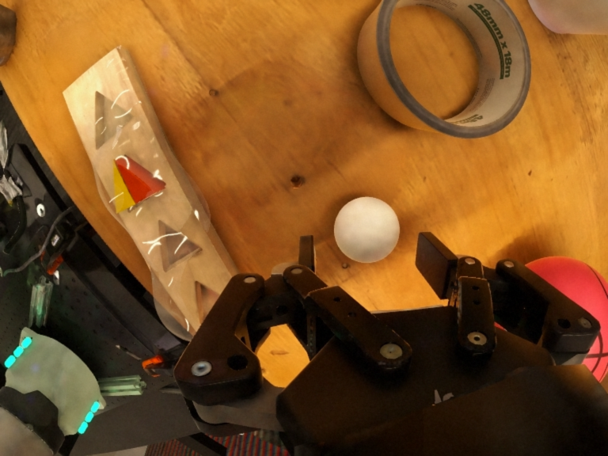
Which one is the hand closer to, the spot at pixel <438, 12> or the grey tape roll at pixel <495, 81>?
Between the spot at pixel <438, 12> and the grey tape roll, the closer to the fingers is the grey tape roll.

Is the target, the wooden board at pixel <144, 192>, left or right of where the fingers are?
For alignment with the wooden board at pixel <144, 192>, the direction of travel is left.

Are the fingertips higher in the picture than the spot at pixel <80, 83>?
No.

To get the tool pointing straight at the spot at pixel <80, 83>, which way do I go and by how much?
For the TCP to aim directly at the spot at pixel <80, 83>, the required in-plane correction is 181 millimeters to the left and 105 millimeters up.

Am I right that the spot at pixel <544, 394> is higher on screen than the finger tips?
No.

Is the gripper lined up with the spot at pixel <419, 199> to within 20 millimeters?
no

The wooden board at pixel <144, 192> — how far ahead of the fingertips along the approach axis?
Measured along the approach axis, the fingertips are short of the wooden board at pixel <144, 192> by 5 millimeters.

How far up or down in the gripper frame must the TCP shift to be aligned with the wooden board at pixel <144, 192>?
To line the gripper up with the wooden board at pixel <144, 192> in its own frame, it must move 31 millimeters up.

